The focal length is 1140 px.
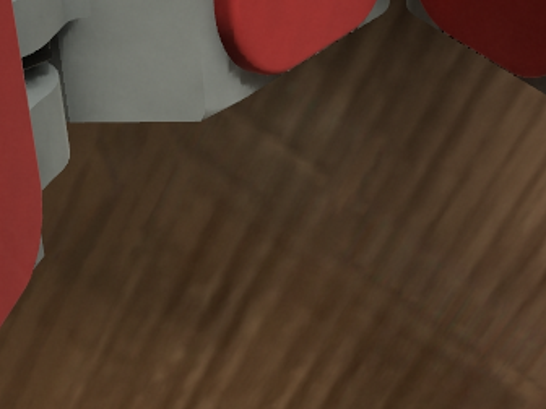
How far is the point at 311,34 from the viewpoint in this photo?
0.118 meters

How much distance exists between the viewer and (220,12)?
107mm

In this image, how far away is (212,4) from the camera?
0.351 feet

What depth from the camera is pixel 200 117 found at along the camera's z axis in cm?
11.1

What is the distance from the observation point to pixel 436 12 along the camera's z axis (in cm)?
12.5
